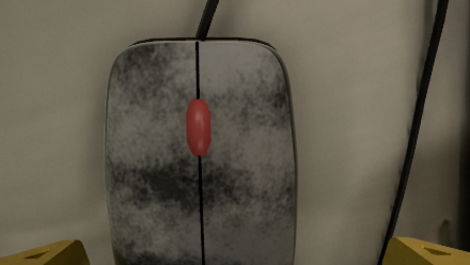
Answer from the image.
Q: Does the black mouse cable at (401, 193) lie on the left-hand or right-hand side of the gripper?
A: right
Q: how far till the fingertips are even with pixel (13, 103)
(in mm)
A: 24
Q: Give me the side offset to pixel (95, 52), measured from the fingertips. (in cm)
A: 4.3 to the left
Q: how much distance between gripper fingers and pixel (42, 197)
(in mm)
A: 75
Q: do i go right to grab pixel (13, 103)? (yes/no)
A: no
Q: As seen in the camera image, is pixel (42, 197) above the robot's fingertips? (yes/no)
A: yes
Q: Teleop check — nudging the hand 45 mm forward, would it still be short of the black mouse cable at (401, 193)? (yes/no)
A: no
